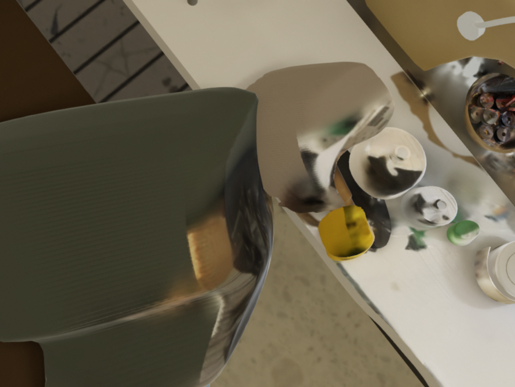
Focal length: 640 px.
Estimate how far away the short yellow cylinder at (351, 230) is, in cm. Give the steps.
Real size ≈ 6.1 cm
Opposite edges: (322, 243), (368, 223)
Size in pixels = √((368 - 322)² + (243 - 223)²) = 50 px
Distance from the camera = focal length · real size / size in pixels = 640 · 6.1 / 50 = 78.1 cm
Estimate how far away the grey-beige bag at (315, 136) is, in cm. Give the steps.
Real size ≈ 16.8 cm
Opposite edges: (257, 147), (386, 125)
Size in pixels = √((386 - 257)² + (147 - 125)²) = 131 px
Distance from the camera = focal length · real size / size in pixels = 640 · 16.8 / 131 = 82.1 cm
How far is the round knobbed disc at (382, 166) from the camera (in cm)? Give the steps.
Real size ≈ 9.6 cm
Opposite edges: (356, 182), (421, 145)
Size in pixels = √((421 - 356)² + (182 - 145)²) = 75 px
Distance from the camera = focal length · real size / size in pixels = 640 · 9.6 / 75 = 81.9 cm
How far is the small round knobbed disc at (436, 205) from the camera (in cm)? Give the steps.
Real size ≈ 7.0 cm
Opposite edges: (401, 210), (456, 203)
Size in pixels = √((456 - 401)² + (210 - 203)²) = 55 px
Distance from the camera = focal length · real size / size in pixels = 640 · 7.0 / 55 = 81.5 cm
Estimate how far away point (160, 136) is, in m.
0.75
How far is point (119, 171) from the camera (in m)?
0.76
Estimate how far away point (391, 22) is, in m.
0.89
